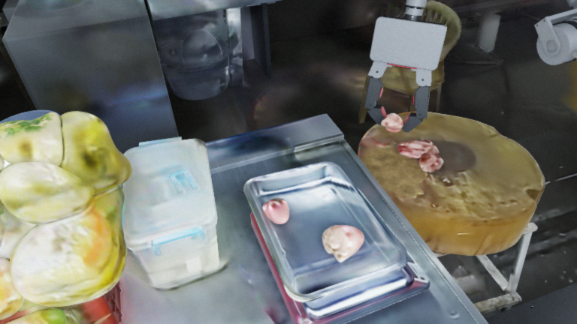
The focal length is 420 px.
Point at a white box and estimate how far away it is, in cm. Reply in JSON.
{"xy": [190, 244], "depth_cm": 91.3}
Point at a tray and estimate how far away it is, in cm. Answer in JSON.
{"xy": [299, 269], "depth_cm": 87.8}
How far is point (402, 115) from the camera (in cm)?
161.6
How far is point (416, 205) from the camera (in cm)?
124.5
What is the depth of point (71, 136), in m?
0.95
